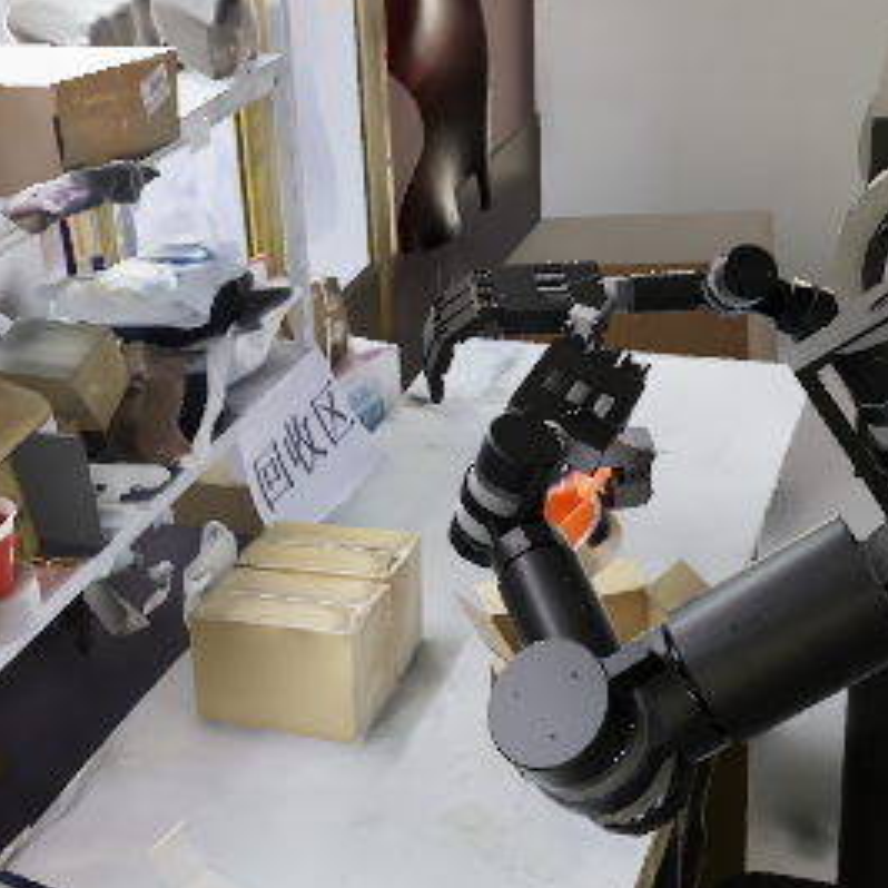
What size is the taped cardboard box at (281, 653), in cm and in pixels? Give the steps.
Real size ≈ 23.4 cm
Edge pixels: (190, 644), (393, 666)
Size in pixels = √((393 − 190)² + (666 − 644)²) = 204 px
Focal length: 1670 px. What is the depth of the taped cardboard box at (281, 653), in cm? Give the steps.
Distance from the camera = focal length × real size / size in pixels = 1670 × 23.4 / 204 = 191.6 cm
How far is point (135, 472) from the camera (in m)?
2.000
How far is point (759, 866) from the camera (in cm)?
278.4
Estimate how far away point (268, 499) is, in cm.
227.3
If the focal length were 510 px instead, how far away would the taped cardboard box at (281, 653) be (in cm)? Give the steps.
Distance from the camera = focal length × real size / size in pixels = 510 × 23.4 / 204 = 58.5 cm
